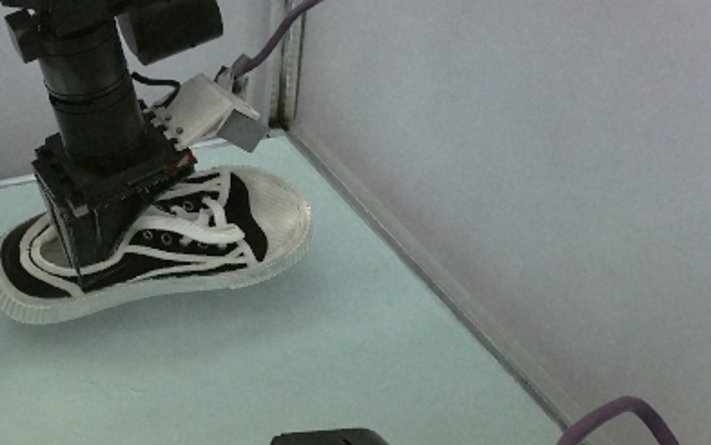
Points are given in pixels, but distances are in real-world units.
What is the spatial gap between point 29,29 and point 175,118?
0.459 ft

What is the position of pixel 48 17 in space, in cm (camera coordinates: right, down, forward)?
(-19.6, -13.0, 101.1)

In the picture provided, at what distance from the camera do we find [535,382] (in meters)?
1.283

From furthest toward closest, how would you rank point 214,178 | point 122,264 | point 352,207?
point 352,207, point 214,178, point 122,264

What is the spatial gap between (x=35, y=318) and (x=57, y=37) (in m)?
0.249

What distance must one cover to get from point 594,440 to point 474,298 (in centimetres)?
18.9

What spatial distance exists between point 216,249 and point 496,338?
10.45 inches

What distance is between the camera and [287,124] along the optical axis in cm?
158.1

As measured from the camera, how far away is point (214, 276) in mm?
1206

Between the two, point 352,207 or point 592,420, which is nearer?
point 592,420

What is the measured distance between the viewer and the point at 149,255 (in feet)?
3.816

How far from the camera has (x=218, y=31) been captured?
1.071 m

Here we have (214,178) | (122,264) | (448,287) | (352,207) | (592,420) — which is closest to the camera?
(592,420)

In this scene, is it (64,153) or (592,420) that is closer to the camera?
(592,420)

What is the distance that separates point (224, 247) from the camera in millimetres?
1198

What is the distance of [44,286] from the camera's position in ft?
3.747

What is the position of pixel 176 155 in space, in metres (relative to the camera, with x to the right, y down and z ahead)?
(-0.123, -0.046, 1.095)

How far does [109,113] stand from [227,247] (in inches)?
7.10

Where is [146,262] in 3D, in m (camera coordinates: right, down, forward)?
(-0.153, 0.029, 1.166)

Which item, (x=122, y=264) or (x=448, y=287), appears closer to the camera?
(x=122, y=264)

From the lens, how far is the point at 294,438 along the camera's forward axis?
560 millimetres

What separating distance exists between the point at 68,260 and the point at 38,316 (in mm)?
59

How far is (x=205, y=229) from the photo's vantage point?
1.181 meters
